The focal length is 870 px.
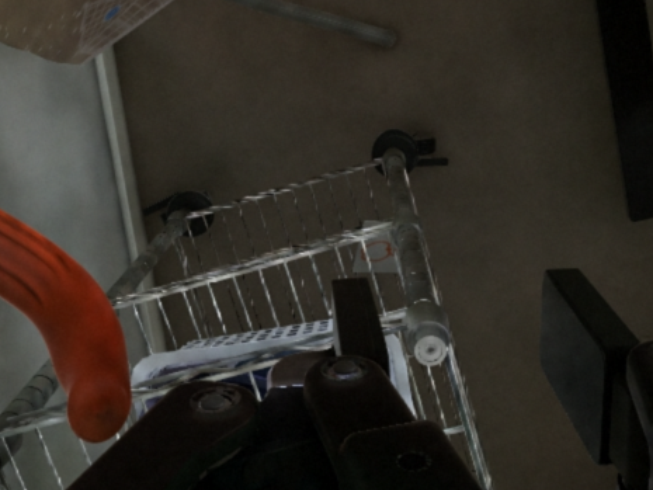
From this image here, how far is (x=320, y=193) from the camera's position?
5.442 feet

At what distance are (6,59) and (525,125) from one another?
90.9 cm

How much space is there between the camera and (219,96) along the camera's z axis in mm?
1614

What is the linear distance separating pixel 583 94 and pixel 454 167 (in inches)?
10.55

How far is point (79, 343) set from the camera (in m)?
0.18

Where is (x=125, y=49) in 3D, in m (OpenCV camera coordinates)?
(-0.366, -0.356, 1.597)

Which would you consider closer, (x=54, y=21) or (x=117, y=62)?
(x=54, y=21)

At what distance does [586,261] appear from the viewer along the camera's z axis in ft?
5.50

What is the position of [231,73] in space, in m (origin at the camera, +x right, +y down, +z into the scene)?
(-0.175, -0.314, 1.602)

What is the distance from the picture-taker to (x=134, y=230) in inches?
63.61

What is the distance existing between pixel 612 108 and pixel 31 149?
3.177 ft

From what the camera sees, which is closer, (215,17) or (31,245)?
(31,245)

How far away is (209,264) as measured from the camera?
170.9 cm

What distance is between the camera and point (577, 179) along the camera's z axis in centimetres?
163.1

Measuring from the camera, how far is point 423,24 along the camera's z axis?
1.56m

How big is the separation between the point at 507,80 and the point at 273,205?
0.49m

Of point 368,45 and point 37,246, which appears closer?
point 37,246

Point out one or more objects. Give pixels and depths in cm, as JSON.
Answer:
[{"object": "wire rack", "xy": [186, 211], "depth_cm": 149.0}, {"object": "metal rack", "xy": [41, 273], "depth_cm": 20.4}]
